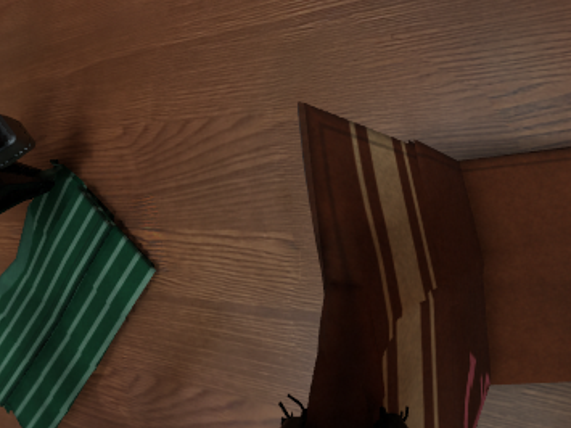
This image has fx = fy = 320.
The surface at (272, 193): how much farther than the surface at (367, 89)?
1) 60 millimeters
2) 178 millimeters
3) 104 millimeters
1
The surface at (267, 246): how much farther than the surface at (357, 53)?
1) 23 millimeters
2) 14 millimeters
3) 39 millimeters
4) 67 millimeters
4
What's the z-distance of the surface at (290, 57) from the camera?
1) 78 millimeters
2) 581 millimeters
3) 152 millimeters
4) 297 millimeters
4
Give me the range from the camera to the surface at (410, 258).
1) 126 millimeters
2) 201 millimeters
1
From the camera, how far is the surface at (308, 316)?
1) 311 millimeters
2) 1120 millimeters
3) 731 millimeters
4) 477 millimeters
1
